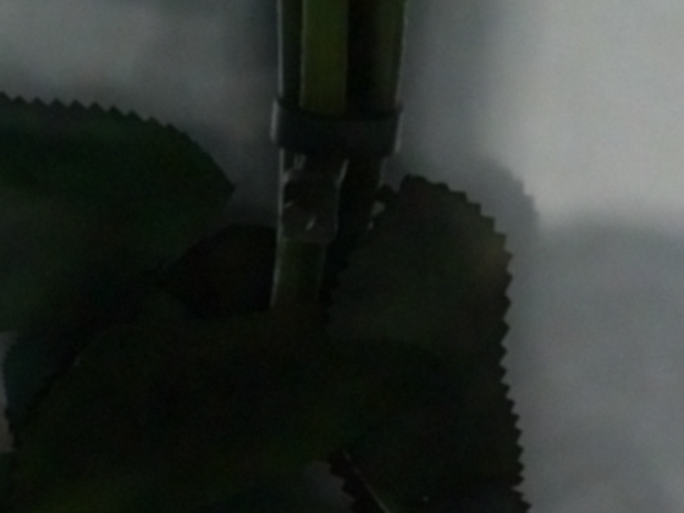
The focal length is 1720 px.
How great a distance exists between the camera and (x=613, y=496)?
0.267 metres

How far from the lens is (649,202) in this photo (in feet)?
0.822

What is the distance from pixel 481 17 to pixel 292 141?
36 millimetres

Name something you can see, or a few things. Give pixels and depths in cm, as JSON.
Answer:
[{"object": "rose", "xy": [266, 373], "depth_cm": 21.9}]

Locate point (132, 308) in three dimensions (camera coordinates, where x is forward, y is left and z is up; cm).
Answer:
(21.9, 2.7, -0.7)

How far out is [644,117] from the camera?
0.246 m

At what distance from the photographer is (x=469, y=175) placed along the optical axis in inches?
9.77

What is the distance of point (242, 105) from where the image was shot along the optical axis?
0.243 metres

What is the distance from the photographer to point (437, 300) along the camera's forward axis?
0.221 metres

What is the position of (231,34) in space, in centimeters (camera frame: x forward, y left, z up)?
(23.9, 1.5, 3.1)

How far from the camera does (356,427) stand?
0.719 ft

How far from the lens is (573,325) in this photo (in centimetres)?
25.7
